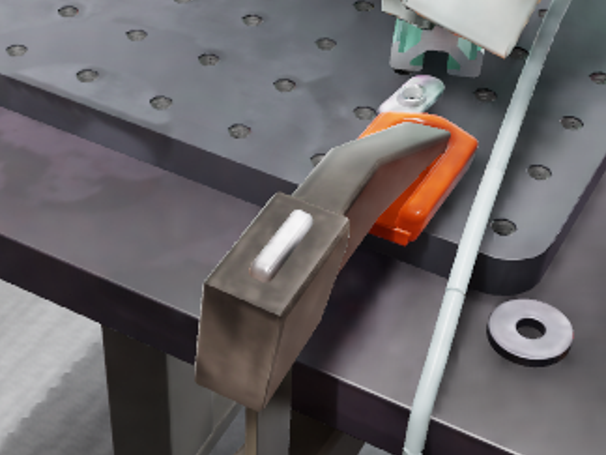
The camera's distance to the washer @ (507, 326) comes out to 29.0 cm.
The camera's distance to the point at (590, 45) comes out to 36.9 cm.
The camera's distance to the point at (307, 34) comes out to 36.8 cm.
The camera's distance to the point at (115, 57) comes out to 35.5 cm.
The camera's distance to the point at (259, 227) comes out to 25.3 cm.
